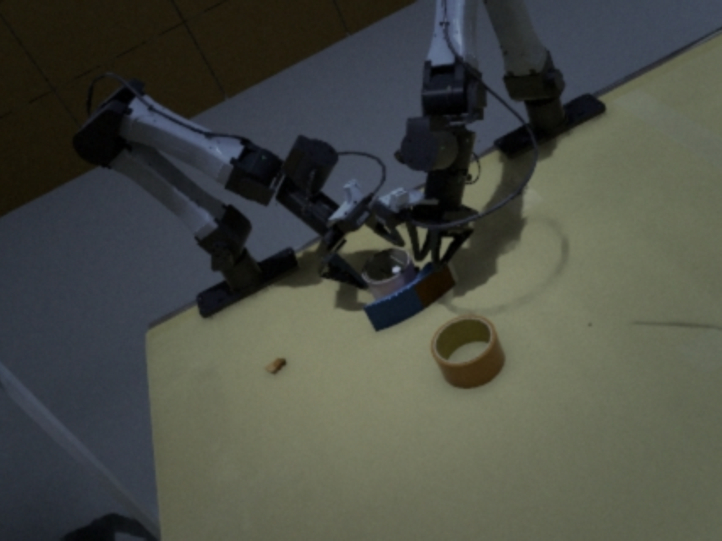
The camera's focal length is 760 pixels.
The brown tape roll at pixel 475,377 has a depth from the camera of 39 in.
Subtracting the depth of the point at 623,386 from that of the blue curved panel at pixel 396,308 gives 9 in.
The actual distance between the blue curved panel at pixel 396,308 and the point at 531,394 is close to 10 in.
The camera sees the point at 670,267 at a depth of 41 in.
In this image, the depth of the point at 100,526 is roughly 90 in.
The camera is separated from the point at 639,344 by 38 in.
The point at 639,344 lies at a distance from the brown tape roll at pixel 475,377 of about 8 in.
